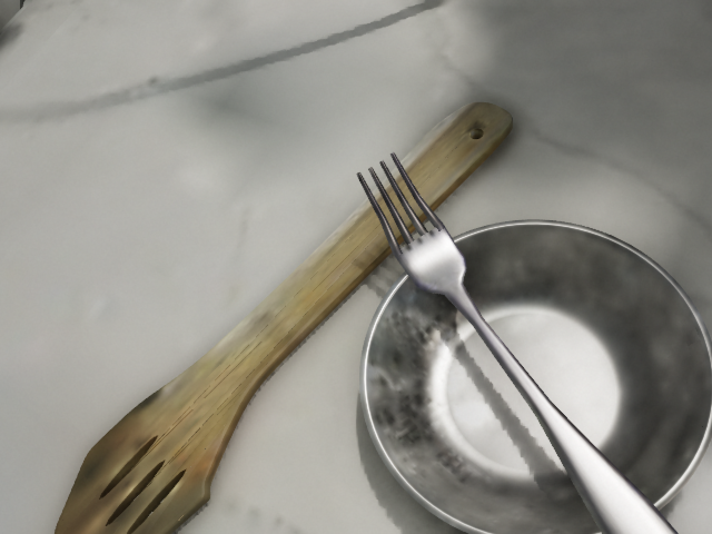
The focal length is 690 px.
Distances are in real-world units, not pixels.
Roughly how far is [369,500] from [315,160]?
18.6 cm

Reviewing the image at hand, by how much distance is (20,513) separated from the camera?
0.326 metres

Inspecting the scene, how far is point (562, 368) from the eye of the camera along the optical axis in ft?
0.964

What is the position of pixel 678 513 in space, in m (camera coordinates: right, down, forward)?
(0.119, 0.091, 0.259)

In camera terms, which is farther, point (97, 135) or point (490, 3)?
point (97, 135)

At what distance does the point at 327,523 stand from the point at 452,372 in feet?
0.272

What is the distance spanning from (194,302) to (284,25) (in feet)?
0.656

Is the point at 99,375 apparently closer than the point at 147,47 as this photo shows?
Yes

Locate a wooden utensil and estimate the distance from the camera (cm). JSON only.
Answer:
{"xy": [190, 431], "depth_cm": 31.6}

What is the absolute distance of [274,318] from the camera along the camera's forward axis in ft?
1.095

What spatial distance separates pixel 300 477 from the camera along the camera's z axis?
11.83 inches

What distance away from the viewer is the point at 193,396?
32.4cm

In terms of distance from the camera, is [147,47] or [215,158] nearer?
[215,158]

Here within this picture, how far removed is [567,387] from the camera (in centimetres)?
28.9

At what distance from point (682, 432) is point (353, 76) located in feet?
0.860

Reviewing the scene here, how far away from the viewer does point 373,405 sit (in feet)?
0.919

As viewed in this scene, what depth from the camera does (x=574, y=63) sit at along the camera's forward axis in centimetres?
37.2

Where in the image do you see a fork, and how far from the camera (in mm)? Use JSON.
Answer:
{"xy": [436, 247], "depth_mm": 303}

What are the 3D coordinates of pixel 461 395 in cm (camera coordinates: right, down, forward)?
(4.5, 5.5, 29.9)
